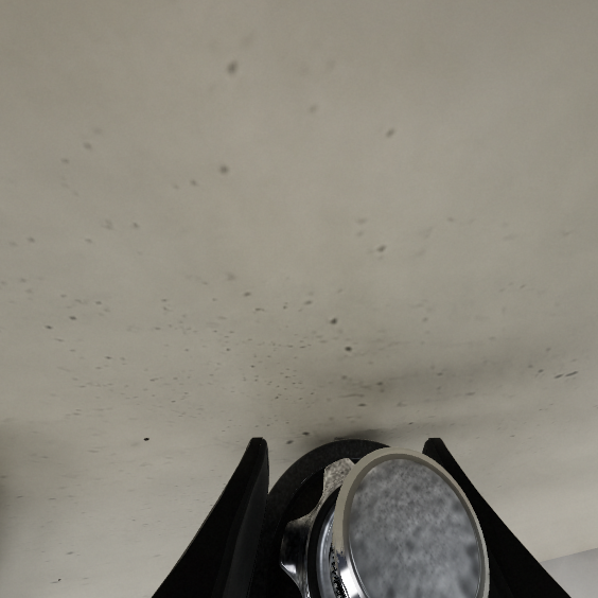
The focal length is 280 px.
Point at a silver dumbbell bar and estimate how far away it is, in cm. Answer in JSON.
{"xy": [393, 543], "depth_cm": 4.3}
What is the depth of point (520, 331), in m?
0.123
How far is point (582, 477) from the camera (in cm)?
24.6
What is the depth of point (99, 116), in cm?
6.0
